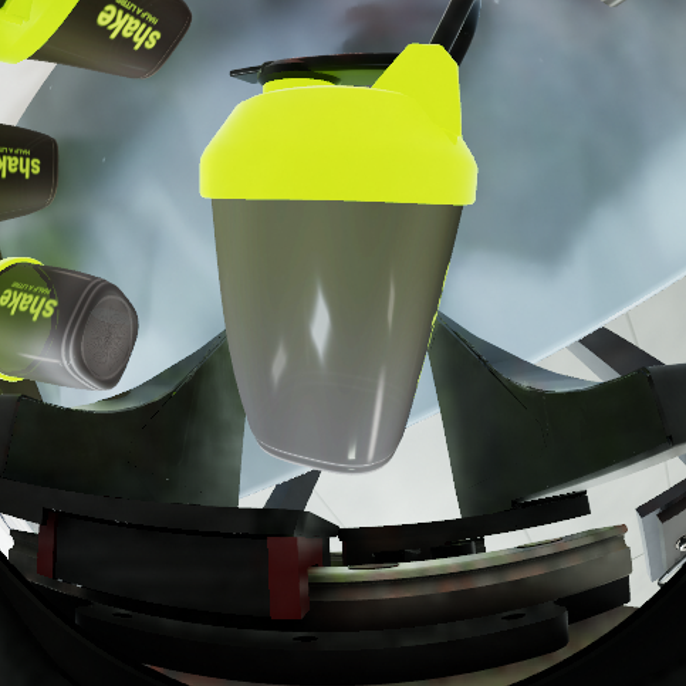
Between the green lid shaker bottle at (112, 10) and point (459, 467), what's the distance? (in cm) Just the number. 25.0
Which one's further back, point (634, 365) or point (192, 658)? point (634, 365)
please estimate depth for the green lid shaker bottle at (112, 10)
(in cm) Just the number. 11.0
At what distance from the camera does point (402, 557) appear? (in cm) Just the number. 9.5
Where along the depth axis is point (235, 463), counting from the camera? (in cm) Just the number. 12.5
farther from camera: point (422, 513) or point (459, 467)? point (422, 513)
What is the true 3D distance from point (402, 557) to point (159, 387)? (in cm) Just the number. 7.9
